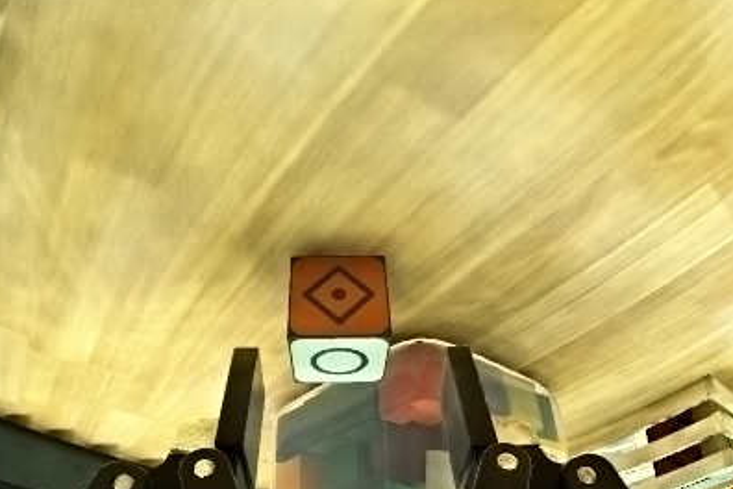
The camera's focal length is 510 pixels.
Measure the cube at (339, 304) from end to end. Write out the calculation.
Actual span ≈ 4.0 cm
Edges: (339, 256), (339, 382)
Apparent span = 382 - 256 = 126 px
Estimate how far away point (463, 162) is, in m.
0.13
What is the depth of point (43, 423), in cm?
28.8
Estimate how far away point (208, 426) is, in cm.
12.2
